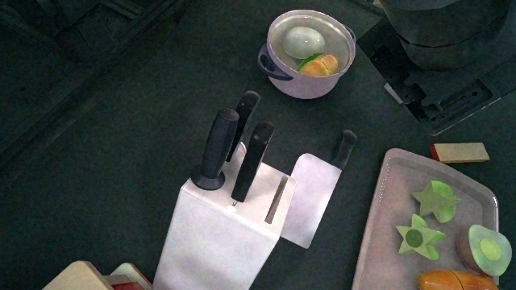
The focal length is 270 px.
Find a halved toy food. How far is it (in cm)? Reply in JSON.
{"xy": [472, 242], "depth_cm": 28.6}
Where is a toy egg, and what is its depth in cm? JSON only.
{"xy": [293, 44], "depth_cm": 37.0}
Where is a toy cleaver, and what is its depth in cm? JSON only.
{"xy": [312, 172], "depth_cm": 32.7}
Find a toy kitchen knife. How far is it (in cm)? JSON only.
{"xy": [250, 164], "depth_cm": 15.8}
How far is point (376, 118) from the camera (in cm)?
37.8
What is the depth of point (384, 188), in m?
0.33
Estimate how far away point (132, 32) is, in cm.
36.4
